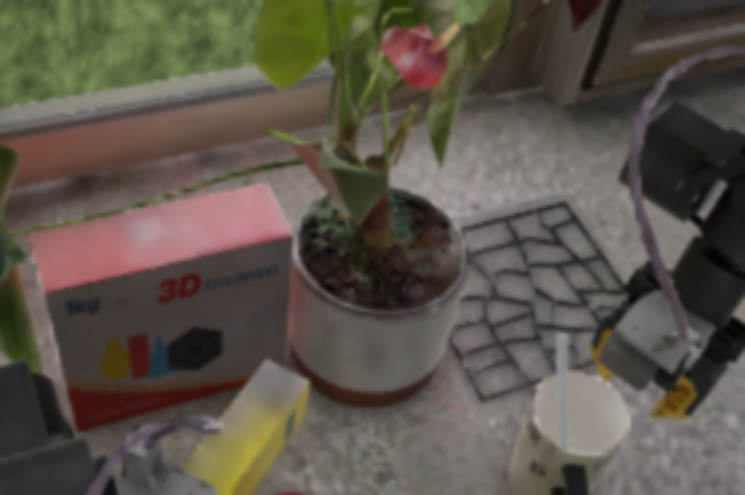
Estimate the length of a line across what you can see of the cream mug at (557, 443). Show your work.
Physical span ≈ 8.3 cm
Opposite edges: (521, 426), (606, 468)
Span in pixels = √((606 - 521)² + (468 - 426)²) = 95 px
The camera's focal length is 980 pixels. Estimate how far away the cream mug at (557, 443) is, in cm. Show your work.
Depth = focal length · physical span / span in pixels = 980 · 8.3 / 95 = 85.6 cm
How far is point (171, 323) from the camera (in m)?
0.864
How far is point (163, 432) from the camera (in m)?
0.580
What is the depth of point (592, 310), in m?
1.122
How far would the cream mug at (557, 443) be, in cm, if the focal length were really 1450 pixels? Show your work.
Depth = focal length · physical span / span in pixels = 1450 · 8.3 / 95 = 126.7 cm
